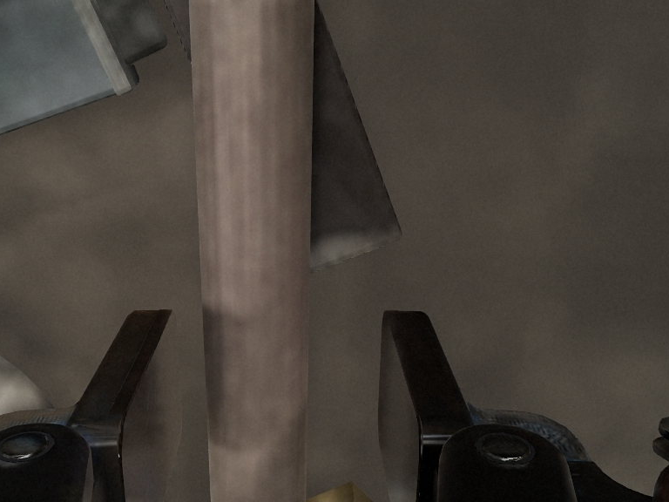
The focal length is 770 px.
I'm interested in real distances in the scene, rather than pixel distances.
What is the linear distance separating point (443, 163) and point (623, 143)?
3.2 centimetres

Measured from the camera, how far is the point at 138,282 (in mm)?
143

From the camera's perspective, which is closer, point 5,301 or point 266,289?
point 266,289

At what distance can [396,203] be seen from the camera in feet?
0.46

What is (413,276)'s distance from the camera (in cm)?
14.5

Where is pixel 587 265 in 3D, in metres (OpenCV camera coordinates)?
(0.047, 0.003, 0.147)

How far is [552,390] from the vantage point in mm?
154

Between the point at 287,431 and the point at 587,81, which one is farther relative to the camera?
the point at 587,81

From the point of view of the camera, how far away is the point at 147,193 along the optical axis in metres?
0.14

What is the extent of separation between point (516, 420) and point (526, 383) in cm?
6.6

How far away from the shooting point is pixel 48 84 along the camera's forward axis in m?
0.11

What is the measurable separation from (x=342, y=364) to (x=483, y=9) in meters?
0.07

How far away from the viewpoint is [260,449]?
0.11 metres

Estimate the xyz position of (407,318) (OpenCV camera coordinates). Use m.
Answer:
(0.010, 0.010, 0.111)

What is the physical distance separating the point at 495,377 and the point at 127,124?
0.09m

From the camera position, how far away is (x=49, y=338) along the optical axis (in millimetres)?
145

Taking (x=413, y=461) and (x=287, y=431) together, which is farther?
(x=287, y=431)
